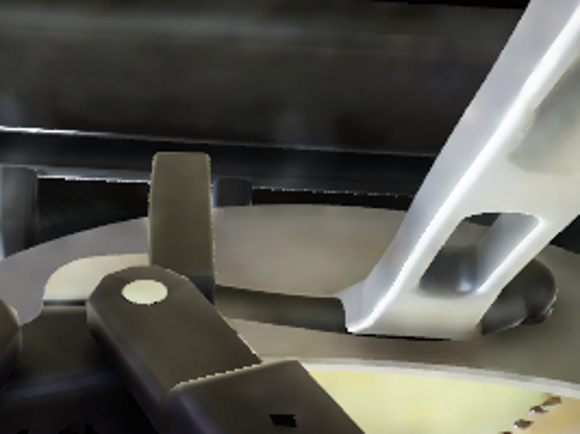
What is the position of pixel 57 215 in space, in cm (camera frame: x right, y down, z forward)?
(-6.7, 0.0, 34.0)

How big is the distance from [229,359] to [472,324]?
0.288ft

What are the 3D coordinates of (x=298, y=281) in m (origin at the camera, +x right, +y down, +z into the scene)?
(0.001, 0.011, 0.211)

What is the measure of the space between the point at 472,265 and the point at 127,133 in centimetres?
11.0

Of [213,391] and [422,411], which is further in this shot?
[422,411]

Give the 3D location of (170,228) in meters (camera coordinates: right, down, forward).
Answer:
(-0.014, 0.001, 0.141)

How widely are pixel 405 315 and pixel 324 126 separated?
0.081 metres

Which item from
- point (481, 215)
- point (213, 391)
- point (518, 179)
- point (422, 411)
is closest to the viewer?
point (213, 391)

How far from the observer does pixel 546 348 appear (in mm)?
208

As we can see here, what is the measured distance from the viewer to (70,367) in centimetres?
11.9

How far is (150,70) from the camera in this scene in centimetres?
24.4

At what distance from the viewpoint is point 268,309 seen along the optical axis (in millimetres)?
203

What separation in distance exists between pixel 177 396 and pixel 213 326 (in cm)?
1.6

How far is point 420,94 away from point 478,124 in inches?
5.12

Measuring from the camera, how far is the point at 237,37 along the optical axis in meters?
0.237

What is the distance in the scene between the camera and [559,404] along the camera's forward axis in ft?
1.066

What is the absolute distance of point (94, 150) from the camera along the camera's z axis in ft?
0.880

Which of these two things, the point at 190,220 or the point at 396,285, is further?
the point at 396,285

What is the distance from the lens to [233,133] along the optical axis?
0.859 feet

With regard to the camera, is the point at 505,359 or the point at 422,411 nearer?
the point at 505,359

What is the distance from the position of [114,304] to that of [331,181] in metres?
0.157

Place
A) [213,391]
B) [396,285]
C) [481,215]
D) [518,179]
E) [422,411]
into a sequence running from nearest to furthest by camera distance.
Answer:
[213,391], [518,179], [396,285], [481,215], [422,411]

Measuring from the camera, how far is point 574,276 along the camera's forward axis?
0.232m
